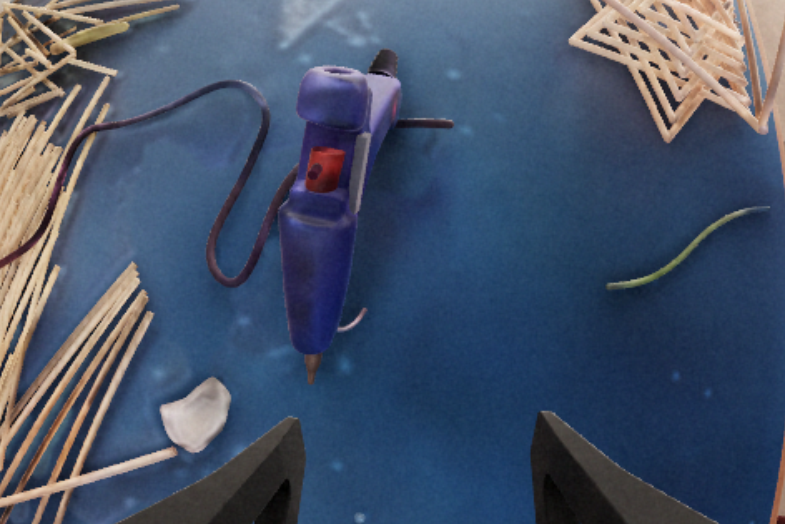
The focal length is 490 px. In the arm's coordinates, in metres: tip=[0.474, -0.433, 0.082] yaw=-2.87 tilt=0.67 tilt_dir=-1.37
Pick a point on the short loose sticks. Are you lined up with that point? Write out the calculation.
Short loose sticks: at (15, 108)
Going straight down, the gripper lands at: (408, 415)
Offset right in the image ≈ -0.261 m
Offset up in the image ≈ 0.172 m
Image right, in the arm's axes = (cos(yaw), sin(yaw)) = (cos(-2.87), sin(-2.87)) = (-0.963, -0.268)
Image up, in the arm's axes = (-sin(yaw), cos(yaw)) = (0.268, -0.963)
Move = offset right · image right + offset up · image up = -0.261 · (-0.963, -0.268) + 0.172 · (0.268, -0.963) = (0.297, -0.096) m
Goal = tip + move = (0.474, -0.433) + (0.297, -0.096) = (0.771, -0.529) m
Distance to move = √(0.297² + (-0.096)²) = 0.312 m
Lined up (within 0.02 m)? 0.312 ≥ 0.02, so no
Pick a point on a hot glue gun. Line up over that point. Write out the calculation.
Hot glue gun: at (353, 107)
Going straight down, the gripper lands at: (408, 415)
Offset right in the image ≈ -0.019 m
Offset up in the image ≈ 0.092 m
Image right, in the arm's axes = (cos(yaw), sin(yaw)) = (cos(-2.87), sin(-2.87)) = (-0.963, -0.268)
Image up, in the arm's axes = (-sin(yaw), cos(yaw)) = (0.268, -0.963)
Move = offset right · image right + offset up · image up = -0.019 · (-0.963, -0.268) + 0.092 · (0.268, -0.963) = (0.043, -0.084) m
Goal = tip + move = (0.474, -0.433) + (0.043, -0.084) = (0.517, -0.517) m
Distance to move = √(0.043² + (-0.084)²) = 0.094 m
Lined up already (within 0.02 m)? 0.094 ≥ 0.02, so no
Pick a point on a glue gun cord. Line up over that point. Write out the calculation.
Glue gun cord: at (243, 180)
Going straight down, the gripper lands at: (408, 415)
Offset right in the image ≈ -0.082 m
Offset up in the image ≈ 0.108 m
Image right, in the arm's axes = (cos(yaw), sin(yaw)) = (cos(-2.87), sin(-2.87)) = (-0.963, -0.268)
Image up, in the arm's axes = (-sin(yaw), cos(yaw)) = (0.268, -0.963)
Move = offset right · image right + offset up · image up = -0.082 · (-0.963, -0.268) + 0.108 · (0.268, -0.963) = (0.108, -0.082) m
Goal = tip + move = (0.474, -0.433) + (0.108, -0.082) = (0.582, -0.515) m
Distance to move = √(0.108² + (-0.082)²) = 0.136 m
Lined up already (within 0.02 m)? 0.136 ≥ 0.02, so no
